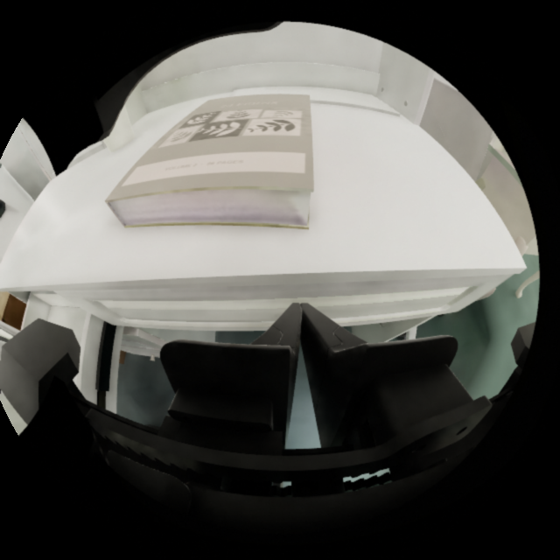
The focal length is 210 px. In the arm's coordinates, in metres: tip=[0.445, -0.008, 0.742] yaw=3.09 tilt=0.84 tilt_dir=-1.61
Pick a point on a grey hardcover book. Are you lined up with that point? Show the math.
Grey hardcover book: pixel (269, 136)
Spot straight below the gripper: (286, 372)
Error right in the picture ≈ -0.023 m
Error up in the picture ≈ 0.147 m
Picture right, in the arm's axes = (cos(yaw), sin(yaw)) = (cos(3.09), sin(3.09)) = (-0.999, 0.052)
Picture up, in the arm's axes = (-sin(yaw), cos(yaw)) = (-0.052, -0.999)
Move = error right * picture right + error up * picture up = -0.023 * (-0.999, 0.052) + 0.147 * (-0.052, -0.999) = (0.015, -0.148) m
Goal = tip + move = (0.445, -0.008) + (0.015, -0.148) = (0.460, -0.156) m
Length of the move = sqrt(0.015^2 + (-0.148)^2) = 0.149 m
Lined up (within 0.02 m)? 0.149 >= 0.02, so no
